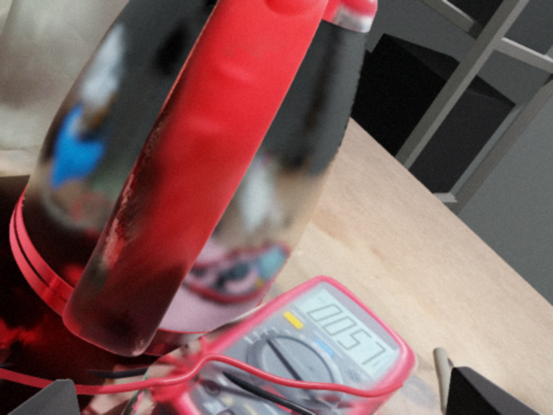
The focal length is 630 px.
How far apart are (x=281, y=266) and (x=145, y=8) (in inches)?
6.03

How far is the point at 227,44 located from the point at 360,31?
0.11 meters

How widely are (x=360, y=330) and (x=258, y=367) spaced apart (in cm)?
10.1

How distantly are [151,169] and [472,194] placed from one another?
1574mm

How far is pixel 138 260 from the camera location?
0.23 metres

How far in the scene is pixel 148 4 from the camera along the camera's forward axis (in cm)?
28.9

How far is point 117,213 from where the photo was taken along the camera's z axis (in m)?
0.22

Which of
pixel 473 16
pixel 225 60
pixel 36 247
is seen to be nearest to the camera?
pixel 225 60

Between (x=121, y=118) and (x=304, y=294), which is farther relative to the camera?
(x=304, y=294)

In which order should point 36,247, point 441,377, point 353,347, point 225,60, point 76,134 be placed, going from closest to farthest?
point 225,60 < point 76,134 < point 36,247 < point 353,347 < point 441,377

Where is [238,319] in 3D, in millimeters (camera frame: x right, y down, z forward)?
(-20, 60, 342)

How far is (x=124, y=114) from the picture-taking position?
288 millimetres

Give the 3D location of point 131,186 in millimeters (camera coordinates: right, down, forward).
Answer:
(-49, -7, 213)

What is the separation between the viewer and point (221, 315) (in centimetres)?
34.1

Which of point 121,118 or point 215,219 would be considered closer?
point 215,219

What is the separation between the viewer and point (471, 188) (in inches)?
65.82

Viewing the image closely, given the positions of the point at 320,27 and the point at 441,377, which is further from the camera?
the point at 441,377

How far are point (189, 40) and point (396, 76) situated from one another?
1.22m

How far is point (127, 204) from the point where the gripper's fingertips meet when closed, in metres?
0.12

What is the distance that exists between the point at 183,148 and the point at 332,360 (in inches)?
7.17

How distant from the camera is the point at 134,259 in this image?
226 millimetres

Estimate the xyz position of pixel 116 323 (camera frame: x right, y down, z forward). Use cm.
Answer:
(-6.3, 4.6, 25.0)

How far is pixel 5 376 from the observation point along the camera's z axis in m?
0.26

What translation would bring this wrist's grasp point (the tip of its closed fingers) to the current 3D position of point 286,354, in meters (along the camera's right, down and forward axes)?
(0.007, 0.043, 0.217)

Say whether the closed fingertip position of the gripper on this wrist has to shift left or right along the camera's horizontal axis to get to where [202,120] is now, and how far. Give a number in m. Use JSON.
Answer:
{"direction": "left", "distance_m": 0.022}

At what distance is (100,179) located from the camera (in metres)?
0.30

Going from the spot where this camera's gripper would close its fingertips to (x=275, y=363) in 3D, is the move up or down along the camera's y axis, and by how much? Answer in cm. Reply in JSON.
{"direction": "down", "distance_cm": 4.5}
